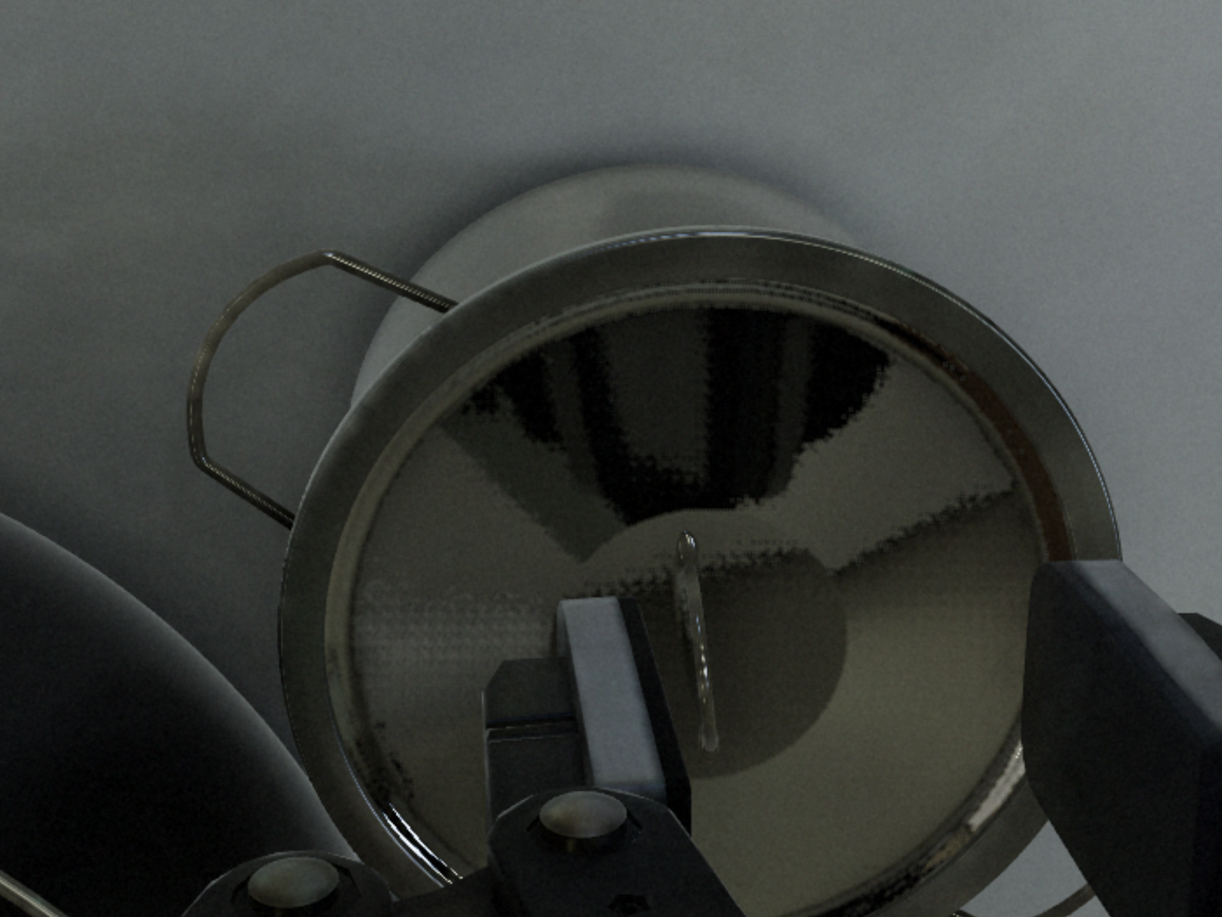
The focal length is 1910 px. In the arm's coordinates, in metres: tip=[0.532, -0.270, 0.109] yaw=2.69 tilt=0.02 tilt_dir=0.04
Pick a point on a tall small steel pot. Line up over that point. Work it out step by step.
Tall small steel pot: pixel (348, 800)
Going straight down, the gripper lands at: (734, 466)
Gap right in the image ≈ -0.046 m
Gap up in the image ≈ -0.040 m
Image right, in the arm's axes = (cos(yaw), sin(yaw)) = (cos(2.69), sin(2.69)) = (-0.900, 0.436)
Image up, in the arm's axes = (-sin(yaw), cos(yaw)) = (-0.436, -0.900)
Move = gap right · image right + gap up · image up = -0.046 · (-0.900, 0.436) + (-0.040) · (-0.436, -0.900) = (0.059, 0.016) m
Target = tip + move = (0.532, -0.270) + (0.059, 0.016) = (0.591, -0.254) m
Distance to move = √(0.059² + 0.016²) = 0.061 m
Lined up already (within 0.02 m)? 0.061 ≥ 0.02, so no
